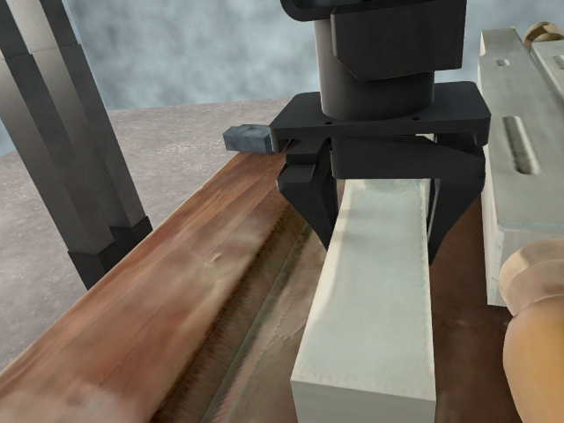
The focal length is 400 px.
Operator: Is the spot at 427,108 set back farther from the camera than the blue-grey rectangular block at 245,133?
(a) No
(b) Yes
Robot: a
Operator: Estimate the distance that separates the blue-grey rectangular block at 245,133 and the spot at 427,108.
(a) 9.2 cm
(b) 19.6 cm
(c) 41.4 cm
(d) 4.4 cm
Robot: c
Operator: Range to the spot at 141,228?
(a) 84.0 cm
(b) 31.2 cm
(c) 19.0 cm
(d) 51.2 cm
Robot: a
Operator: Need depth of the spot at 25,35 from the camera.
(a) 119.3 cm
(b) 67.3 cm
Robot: b
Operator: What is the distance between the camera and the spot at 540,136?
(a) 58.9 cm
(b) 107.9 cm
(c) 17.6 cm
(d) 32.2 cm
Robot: d
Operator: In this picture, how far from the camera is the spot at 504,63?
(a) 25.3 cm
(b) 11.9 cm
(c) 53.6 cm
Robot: c
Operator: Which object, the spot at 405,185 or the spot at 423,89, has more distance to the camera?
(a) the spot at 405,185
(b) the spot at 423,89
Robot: a
